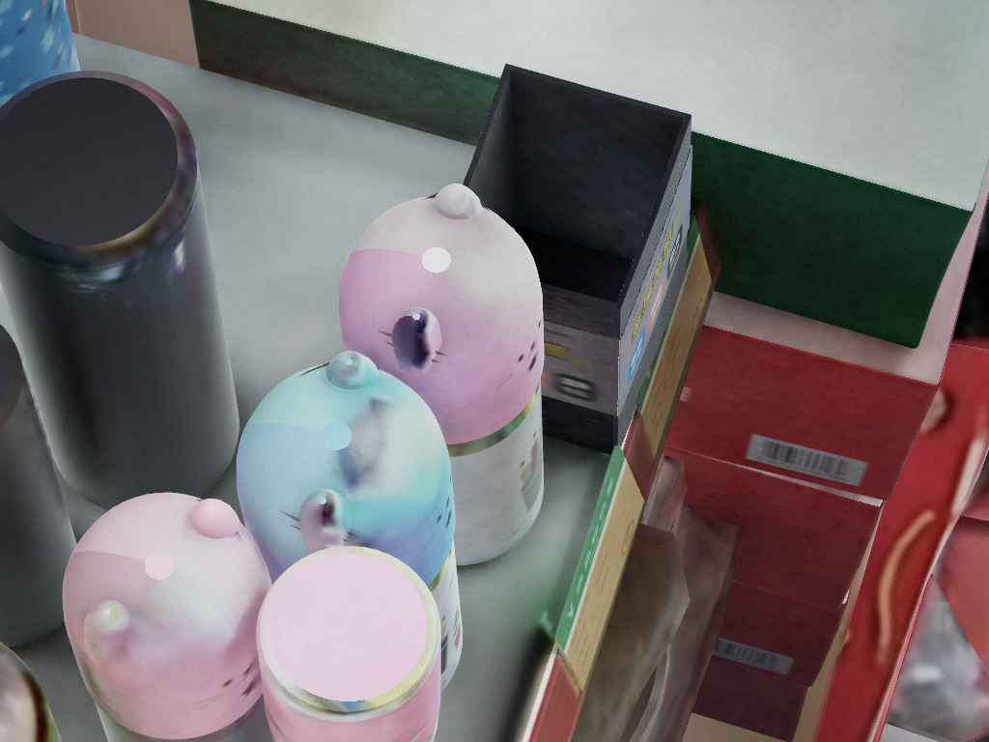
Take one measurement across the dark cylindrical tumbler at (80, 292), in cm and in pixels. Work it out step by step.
True span ≈ 6.1 cm
Edge pixels: (6, 305), (215, 271)
Span in the image = √((215 - 6)² + (305 - 271)²) = 212 px
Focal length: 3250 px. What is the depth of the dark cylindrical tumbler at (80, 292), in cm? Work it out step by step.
Depth = focal length × true span / span in the image = 3250 × 6.1 / 212 = 93.5 cm
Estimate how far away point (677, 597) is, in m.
1.180
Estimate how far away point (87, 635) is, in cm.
87.0
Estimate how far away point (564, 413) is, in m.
1.049
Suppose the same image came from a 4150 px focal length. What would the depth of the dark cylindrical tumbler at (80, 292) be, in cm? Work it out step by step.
Depth = focal length × true span / span in the image = 4150 × 6.1 / 212 = 119.4 cm
